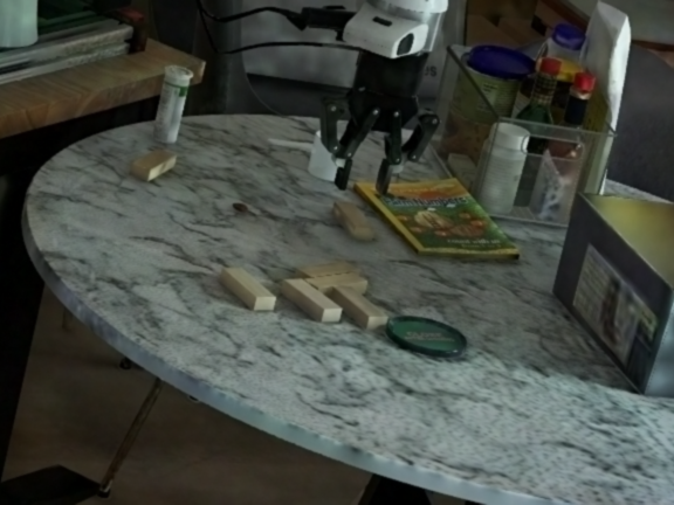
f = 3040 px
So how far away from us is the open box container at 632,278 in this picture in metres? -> 3.20 m.
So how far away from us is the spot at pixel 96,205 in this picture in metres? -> 3.30 m.
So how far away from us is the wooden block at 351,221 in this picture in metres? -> 3.40 m.
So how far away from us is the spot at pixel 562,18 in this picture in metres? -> 5.17 m.
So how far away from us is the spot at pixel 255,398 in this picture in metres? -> 2.91 m.
